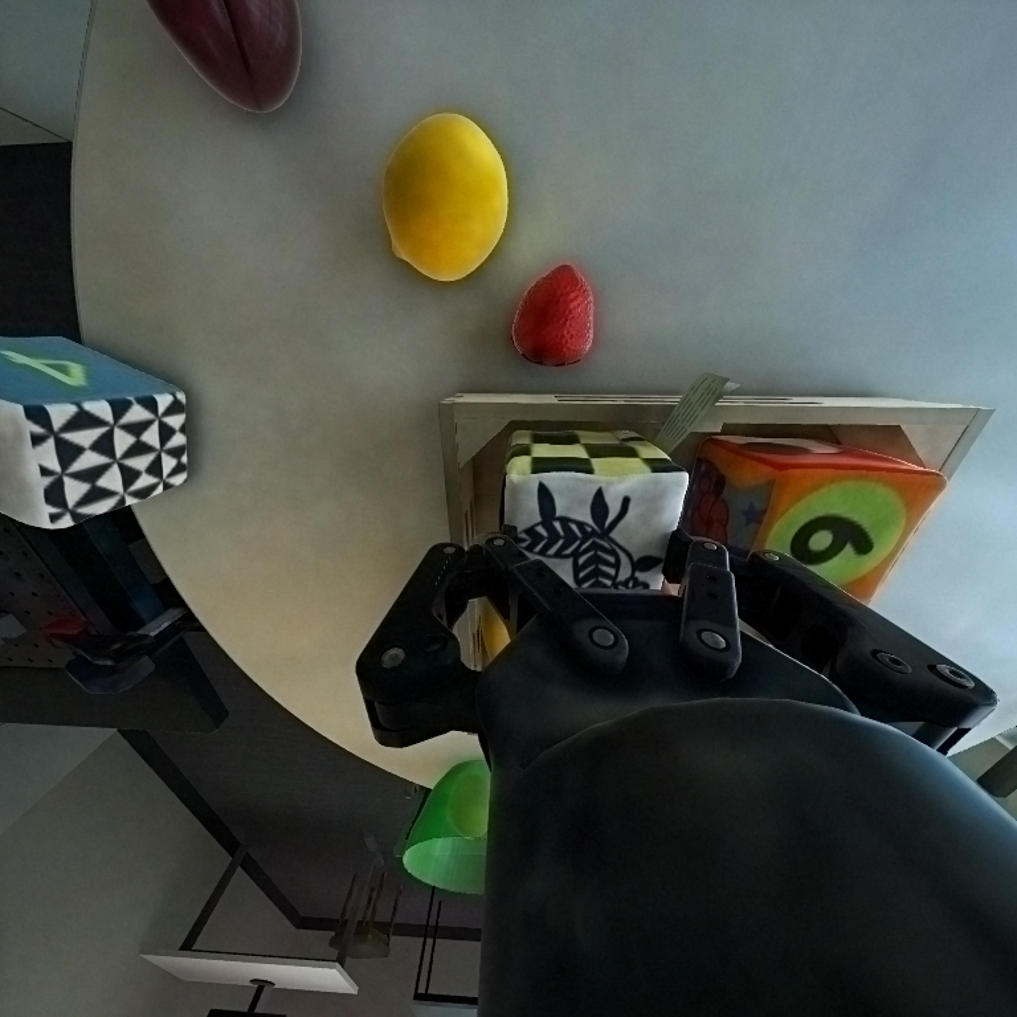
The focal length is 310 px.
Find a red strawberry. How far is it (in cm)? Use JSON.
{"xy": [564, 297], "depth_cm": 15.1}
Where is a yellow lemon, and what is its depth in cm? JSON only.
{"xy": [432, 166], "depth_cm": 12.7}
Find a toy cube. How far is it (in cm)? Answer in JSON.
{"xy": [615, 529], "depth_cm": 13.5}
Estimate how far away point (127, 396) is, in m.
0.184
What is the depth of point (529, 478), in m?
0.128
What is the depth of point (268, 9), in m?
0.121
